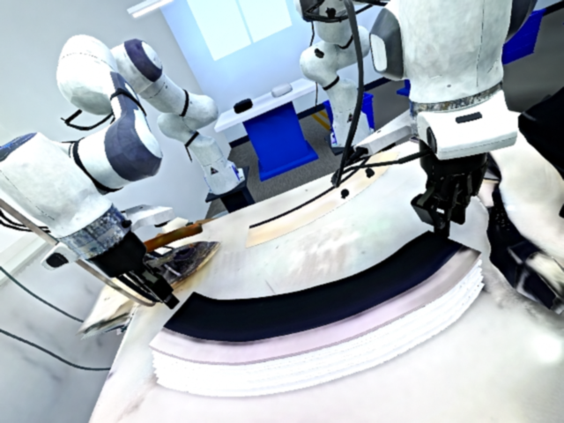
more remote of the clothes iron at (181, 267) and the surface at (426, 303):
The clothes iron at (181, 267).
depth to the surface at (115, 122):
0.400 metres.
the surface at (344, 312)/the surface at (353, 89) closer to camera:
The surface at (344, 312).
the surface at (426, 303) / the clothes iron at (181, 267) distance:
0.625 metres.
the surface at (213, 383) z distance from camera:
0.419 metres.
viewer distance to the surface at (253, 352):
0.390 metres.
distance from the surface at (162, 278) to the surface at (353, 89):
0.895 metres.
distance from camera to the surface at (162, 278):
0.422 metres.
